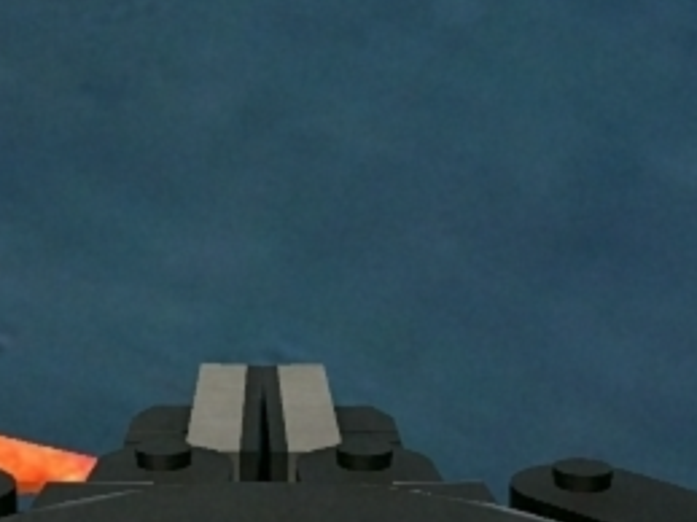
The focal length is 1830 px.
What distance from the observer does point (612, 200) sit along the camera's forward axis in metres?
0.352

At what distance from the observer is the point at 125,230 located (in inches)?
13.53

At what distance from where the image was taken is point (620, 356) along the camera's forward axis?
13.14 inches

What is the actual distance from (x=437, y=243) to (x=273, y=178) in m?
0.034

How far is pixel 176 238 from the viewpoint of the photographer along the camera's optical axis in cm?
34.3

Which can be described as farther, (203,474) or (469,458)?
(469,458)

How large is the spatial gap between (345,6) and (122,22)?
4.6 centimetres

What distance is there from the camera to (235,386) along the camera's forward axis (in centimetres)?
19.0

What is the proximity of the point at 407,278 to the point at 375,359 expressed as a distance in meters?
0.018

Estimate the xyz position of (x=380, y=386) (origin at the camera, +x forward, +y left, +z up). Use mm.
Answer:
(328, -6, -22)

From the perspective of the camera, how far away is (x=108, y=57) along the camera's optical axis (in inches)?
14.37

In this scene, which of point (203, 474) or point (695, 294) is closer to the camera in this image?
point (203, 474)

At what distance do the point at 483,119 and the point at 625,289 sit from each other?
0.045 metres

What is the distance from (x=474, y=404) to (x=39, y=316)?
0.265ft

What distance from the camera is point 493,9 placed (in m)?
0.375

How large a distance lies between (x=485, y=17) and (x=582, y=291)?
0.066 meters

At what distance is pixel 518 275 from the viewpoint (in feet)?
1.121

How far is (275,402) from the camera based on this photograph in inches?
7.22

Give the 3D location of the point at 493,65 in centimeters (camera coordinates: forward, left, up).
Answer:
(36.7, -2.9, 3.9)

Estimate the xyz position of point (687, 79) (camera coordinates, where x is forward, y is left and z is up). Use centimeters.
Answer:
(36.8, -6.7, 3.6)
